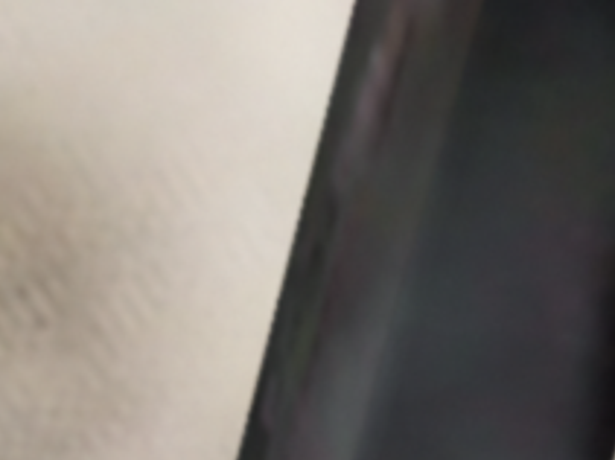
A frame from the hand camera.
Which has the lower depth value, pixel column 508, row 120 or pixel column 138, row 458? pixel column 508, row 120
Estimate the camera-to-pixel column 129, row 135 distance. 192 mm
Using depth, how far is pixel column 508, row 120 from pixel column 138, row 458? 51 mm
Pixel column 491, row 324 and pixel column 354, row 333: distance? 12 mm
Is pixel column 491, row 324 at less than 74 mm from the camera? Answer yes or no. no
